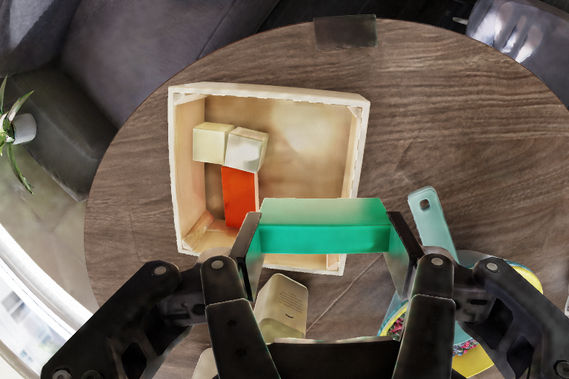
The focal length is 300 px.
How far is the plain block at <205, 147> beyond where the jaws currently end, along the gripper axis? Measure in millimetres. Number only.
93
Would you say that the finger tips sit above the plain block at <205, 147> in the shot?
no
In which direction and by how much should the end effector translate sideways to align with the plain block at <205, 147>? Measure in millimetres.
left: 88
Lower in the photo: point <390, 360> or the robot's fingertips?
point <390, 360>
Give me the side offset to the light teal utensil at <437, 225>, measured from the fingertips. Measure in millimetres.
right: 84
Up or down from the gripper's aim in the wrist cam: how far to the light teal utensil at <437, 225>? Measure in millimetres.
down: 33
